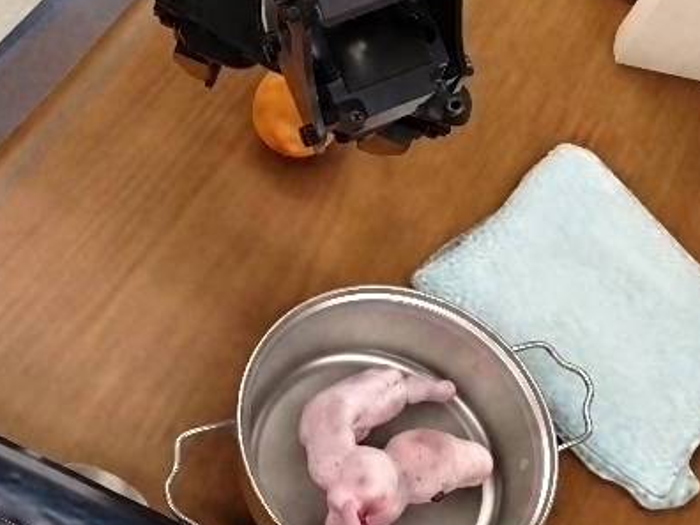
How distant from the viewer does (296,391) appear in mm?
423

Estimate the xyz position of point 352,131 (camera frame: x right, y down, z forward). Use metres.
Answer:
(0.001, -0.034, 0.336)

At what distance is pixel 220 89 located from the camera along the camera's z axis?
48.1 centimetres

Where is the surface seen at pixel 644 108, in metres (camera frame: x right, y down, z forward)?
(0.126, -0.066, 0.545)

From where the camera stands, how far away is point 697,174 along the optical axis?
0.534 meters

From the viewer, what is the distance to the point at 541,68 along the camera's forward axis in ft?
1.768

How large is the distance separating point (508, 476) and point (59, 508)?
0.533ft

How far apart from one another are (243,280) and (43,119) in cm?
8.7

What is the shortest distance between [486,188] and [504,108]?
4.3cm

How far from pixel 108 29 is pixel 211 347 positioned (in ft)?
0.442

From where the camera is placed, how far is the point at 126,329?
418 millimetres

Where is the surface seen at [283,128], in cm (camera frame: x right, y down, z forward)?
(-2.2, -4.6, 45.1)

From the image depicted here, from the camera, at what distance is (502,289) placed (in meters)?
0.460

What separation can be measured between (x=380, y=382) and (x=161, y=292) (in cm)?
7.8

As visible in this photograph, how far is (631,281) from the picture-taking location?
18.88 inches

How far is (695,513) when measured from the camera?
0.444m

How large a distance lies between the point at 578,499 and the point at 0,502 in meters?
0.202

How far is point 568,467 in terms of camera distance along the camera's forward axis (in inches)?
17.26
